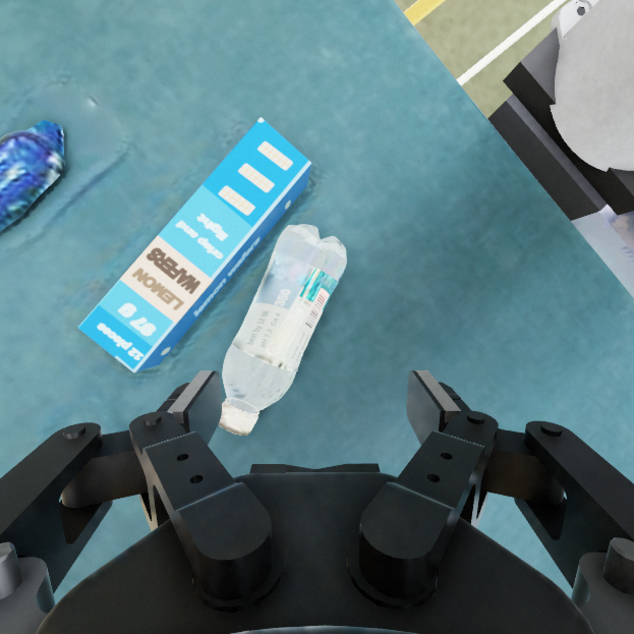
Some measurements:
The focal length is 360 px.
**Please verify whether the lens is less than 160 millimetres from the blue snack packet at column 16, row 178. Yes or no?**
No

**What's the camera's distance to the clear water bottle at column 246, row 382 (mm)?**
Around 264 millimetres

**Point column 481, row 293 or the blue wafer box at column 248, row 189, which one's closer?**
The blue wafer box at column 248, row 189

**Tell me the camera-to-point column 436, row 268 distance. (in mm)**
Around 333 millimetres

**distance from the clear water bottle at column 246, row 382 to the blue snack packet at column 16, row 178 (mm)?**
Around 240 millimetres

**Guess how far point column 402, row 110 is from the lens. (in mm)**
Around 330 millimetres

